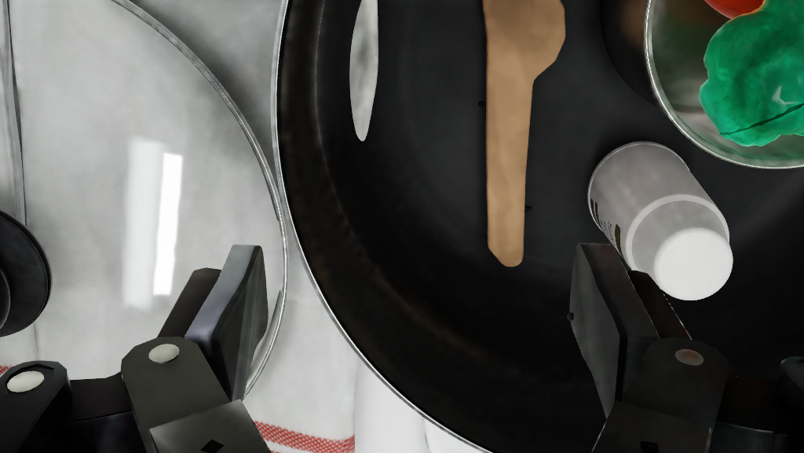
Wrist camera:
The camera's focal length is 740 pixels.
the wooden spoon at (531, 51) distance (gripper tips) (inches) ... 6
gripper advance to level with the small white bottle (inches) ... 3
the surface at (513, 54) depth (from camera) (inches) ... 11
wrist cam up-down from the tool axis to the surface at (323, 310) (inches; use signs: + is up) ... -4
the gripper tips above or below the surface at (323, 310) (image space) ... above
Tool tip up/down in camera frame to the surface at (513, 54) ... up
